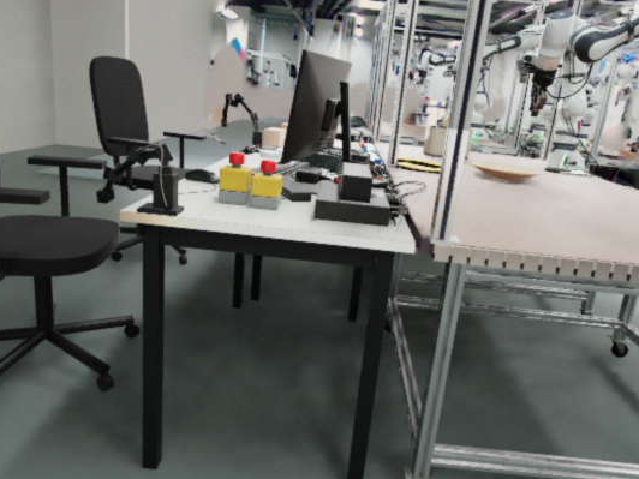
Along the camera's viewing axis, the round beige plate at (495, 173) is 2.1 m out.
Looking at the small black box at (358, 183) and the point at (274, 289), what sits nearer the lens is the small black box at (358, 183).
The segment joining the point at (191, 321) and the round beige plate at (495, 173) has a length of 1.5 m.
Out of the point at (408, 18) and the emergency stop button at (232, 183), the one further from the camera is the point at (408, 18).
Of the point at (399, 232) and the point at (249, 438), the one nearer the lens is the point at (399, 232).
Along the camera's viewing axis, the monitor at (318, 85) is 1.4 m out.
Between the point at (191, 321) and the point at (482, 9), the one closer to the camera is the point at (482, 9).
